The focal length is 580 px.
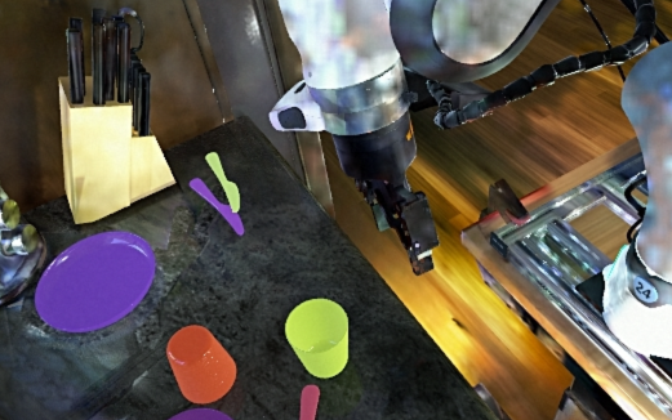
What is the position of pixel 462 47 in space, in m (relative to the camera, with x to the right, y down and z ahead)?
(0.082, -0.106, 0.381)

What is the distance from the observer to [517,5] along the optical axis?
0.373m

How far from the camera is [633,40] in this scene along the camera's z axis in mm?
337

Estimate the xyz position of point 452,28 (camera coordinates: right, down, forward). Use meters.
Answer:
(0.074, -0.116, 0.374)

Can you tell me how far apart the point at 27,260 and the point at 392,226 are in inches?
26.02

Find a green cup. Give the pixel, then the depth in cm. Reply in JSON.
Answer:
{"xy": [310, 322], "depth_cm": 74.6}

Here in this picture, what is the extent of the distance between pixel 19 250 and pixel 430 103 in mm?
688

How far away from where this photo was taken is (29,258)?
3.051 feet

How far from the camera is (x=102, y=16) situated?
2.818ft

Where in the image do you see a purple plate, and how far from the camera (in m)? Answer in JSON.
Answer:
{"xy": [106, 271], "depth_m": 0.914}

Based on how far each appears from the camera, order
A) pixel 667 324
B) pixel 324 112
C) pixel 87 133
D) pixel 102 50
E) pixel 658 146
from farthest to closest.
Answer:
pixel 87 133 > pixel 102 50 > pixel 667 324 > pixel 658 146 > pixel 324 112

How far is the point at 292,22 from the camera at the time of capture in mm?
470

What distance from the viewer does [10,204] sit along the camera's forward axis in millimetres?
857

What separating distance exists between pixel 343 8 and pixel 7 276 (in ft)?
2.385

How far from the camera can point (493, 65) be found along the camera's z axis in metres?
0.399

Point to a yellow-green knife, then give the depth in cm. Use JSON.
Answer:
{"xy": [213, 159], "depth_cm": 106.1}

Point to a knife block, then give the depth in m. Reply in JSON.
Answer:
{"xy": [93, 143], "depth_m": 0.906}

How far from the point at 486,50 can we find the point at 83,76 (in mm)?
691

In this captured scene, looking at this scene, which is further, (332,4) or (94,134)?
(94,134)

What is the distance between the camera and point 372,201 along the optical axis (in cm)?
65.6

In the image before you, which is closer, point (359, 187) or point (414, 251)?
point (414, 251)
